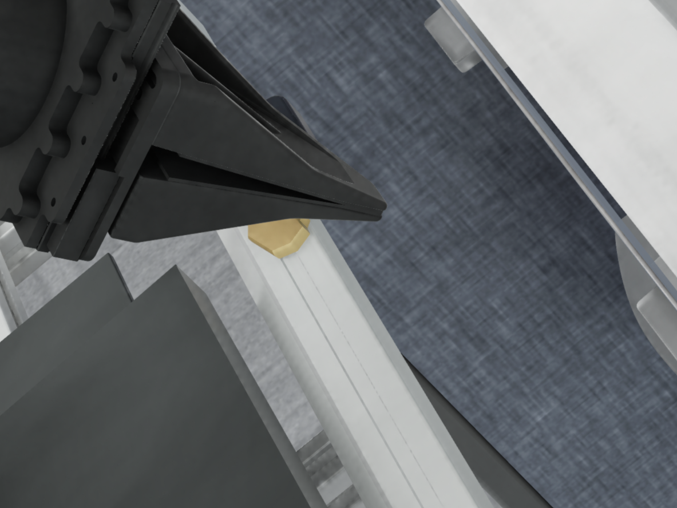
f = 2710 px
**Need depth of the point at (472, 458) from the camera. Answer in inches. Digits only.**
50.5

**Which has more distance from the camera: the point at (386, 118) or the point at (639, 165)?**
point at (386, 118)

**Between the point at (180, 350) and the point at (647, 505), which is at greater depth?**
point at (647, 505)

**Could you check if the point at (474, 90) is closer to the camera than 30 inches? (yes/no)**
no

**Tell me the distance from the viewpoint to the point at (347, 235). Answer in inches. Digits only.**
47.0

